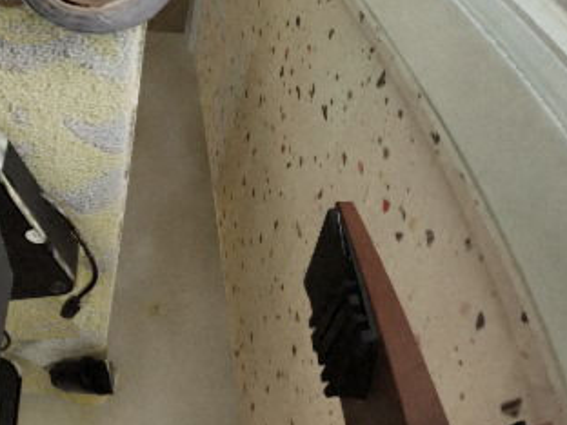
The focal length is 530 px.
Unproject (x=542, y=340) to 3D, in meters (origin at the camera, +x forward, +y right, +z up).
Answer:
(0.179, 0.097, -0.049)

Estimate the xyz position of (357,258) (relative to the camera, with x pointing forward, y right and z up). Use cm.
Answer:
(11.0, 1.5, -1.0)

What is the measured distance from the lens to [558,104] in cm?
19.5

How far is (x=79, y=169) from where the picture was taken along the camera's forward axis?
27.8 centimetres

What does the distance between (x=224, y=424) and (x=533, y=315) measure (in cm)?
48.5

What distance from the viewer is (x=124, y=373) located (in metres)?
0.597

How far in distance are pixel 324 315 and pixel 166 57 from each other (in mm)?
1006

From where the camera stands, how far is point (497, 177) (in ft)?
0.683

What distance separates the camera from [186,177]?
83.0 centimetres

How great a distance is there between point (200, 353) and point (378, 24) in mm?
475

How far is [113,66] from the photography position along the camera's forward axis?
0.760 feet

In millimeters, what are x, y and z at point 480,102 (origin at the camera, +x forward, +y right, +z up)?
(217, 87, 43)

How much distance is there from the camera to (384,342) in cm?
9.7

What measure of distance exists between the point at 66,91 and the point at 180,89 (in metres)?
0.761

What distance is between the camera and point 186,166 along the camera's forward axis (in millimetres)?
845

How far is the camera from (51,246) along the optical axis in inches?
11.17
